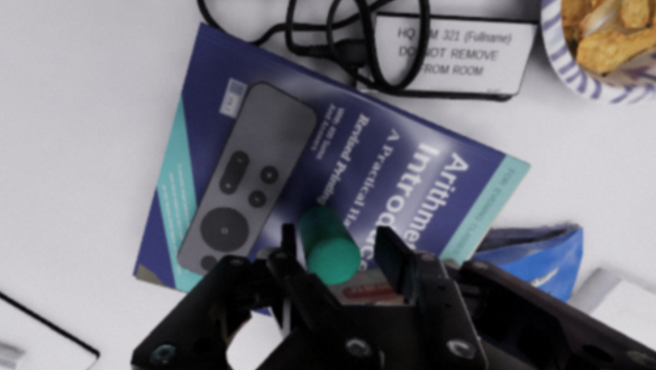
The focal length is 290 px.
Prompt: The green cylinder at (331, 243) or the dark grey remote at (277, 127), farther from camera?
Response: The dark grey remote.

Prompt: Give the 3D distance separating the dark grey remote at (277, 127) and the green cylinder at (331, 243). Roughly is fine.
Response: 3 inches.

Prompt: does point (187, 107) sit closer to the lens than point (469, 224) does
Response: Yes.

Prompt: Taking point (426, 152) as the reference, how far behind it is point (587, 305) in depth? Roughly is fine.
Response: 4 inches.

Prompt: Find out if point (425, 25) is farther than 4 inches from the camera
Response: Yes.

Prompt: Camera distance of point (525, 127)? Roughly is fine.
Response: 11 inches.

